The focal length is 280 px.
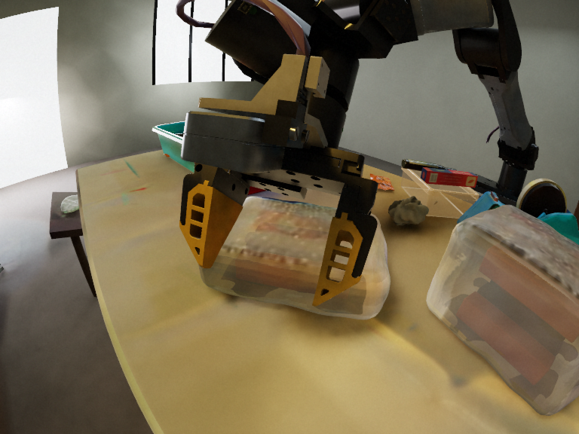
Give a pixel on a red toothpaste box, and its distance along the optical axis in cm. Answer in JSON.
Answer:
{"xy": [454, 176], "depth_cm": 40.6}

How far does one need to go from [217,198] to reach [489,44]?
398 millimetres

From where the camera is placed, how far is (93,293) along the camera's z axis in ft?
3.371

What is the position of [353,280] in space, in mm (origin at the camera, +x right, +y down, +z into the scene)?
(39, 39, 164)

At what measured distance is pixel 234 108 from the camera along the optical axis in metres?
0.119

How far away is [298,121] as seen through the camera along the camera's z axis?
11.4cm

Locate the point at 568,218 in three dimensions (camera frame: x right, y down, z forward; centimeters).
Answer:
(38.2, 0.3, 24.7)

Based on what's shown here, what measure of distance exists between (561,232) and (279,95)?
41.2 cm

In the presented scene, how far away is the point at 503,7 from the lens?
0.682 feet

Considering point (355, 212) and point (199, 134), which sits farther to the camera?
point (355, 212)

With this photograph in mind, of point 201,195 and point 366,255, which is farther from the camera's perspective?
point 201,195

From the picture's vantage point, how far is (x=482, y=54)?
0.920ft

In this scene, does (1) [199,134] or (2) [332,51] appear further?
(2) [332,51]

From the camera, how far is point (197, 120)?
0.114 meters

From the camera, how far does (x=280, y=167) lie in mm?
142

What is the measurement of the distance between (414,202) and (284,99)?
1.031 ft

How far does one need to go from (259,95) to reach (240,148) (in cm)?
2.7

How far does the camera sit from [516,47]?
24.7 centimetres
